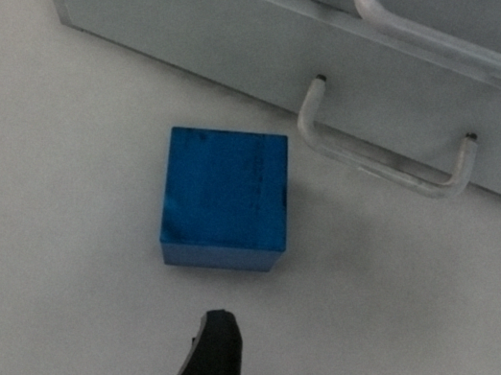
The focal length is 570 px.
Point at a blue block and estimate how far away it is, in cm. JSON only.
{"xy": [216, 183], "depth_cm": 22.1}
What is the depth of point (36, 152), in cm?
27.3
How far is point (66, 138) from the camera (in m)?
0.276
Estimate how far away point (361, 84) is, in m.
0.223
